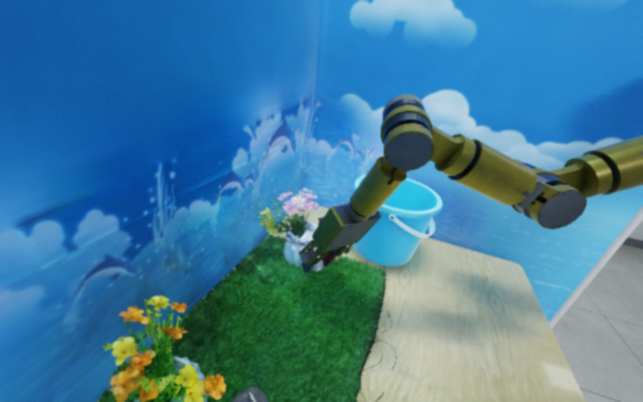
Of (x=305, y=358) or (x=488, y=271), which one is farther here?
(x=488, y=271)

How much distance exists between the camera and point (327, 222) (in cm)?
45.2

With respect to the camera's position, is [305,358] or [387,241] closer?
[305,358]

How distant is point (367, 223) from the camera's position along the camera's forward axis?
0.463m

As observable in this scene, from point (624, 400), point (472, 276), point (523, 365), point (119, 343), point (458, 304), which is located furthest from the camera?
point (624, 400)

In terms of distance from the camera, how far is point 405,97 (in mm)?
381

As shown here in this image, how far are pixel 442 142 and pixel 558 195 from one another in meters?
0.218

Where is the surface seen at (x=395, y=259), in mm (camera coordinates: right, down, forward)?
(184, 146, 661)

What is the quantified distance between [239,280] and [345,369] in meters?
0.275

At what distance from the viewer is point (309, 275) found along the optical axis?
60.9cm

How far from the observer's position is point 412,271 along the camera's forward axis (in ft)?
2.211

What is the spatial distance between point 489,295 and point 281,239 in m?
0.530

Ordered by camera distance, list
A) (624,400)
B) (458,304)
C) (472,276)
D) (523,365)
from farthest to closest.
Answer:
(624,400), (472,276), (458,304), (523,365)

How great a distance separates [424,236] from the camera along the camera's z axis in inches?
24.12

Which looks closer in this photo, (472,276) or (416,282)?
(416,282)

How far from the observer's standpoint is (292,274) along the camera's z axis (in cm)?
60.6

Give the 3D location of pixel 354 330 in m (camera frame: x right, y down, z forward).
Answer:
(0.062, 0.244, 0.500)

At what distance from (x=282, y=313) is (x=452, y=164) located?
1.315 feet

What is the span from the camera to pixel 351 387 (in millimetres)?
414

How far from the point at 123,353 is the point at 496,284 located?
76.2 cm

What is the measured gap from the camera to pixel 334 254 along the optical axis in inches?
22.55

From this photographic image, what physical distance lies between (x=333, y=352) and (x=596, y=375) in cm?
169.2

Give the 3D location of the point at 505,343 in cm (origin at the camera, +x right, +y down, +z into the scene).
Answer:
(36.4, 28.1, 52.4)
